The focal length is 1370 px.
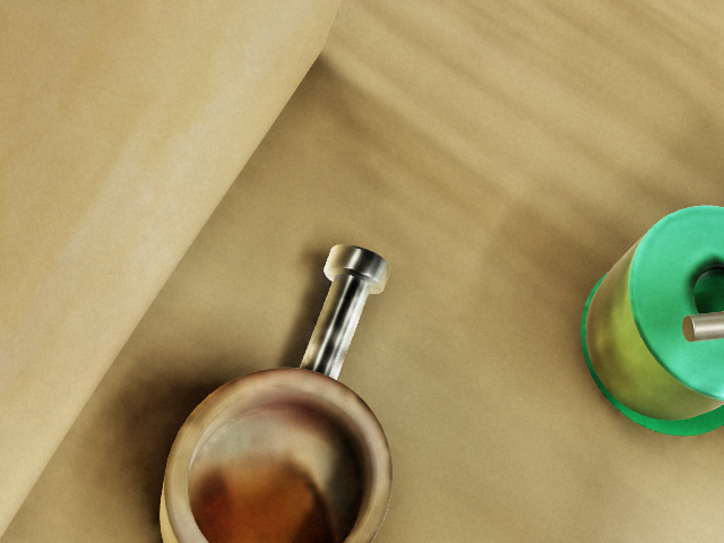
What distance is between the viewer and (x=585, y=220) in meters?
0.371

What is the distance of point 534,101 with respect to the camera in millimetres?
380

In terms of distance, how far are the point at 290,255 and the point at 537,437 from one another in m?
0.078

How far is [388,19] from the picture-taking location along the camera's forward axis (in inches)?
14.95

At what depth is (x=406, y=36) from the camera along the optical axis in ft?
1.244

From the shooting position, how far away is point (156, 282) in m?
0.320

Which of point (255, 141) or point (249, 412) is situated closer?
point (249, 412)

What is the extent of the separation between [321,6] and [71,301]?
148 mm

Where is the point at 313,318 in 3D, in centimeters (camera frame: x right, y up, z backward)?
(-1.2, -1.2, -34.5)

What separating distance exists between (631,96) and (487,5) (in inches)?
1.91

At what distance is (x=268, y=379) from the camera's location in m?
0.310

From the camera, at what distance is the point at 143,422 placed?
32.8cm

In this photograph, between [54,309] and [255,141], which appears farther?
[255,141]

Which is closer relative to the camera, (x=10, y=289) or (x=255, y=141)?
(x=10, y=289)

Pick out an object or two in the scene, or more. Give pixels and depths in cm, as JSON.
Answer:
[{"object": "metal bolt", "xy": [328, 336], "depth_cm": 33.4}]

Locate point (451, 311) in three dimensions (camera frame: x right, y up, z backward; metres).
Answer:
(0.023, -0.010, -0.354)

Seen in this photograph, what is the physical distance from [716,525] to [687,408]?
33 millimetres

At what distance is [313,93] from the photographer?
367 mm
